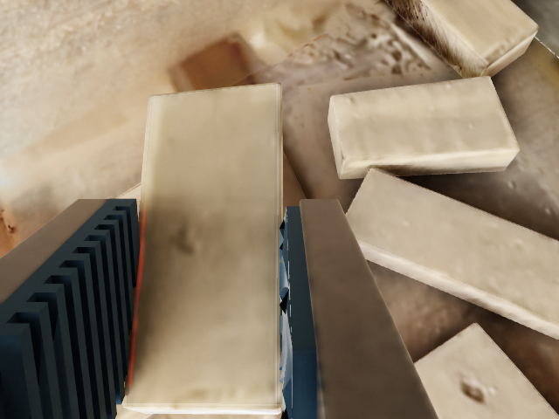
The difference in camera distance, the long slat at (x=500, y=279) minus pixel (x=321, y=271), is 0.084 m.
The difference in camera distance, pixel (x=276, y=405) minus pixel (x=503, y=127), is -0.080 m.
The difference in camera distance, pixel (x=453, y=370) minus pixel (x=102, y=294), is 0.066 m.
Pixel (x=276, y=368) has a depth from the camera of 0.080 m.
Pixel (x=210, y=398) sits 0.078 m from the camera.
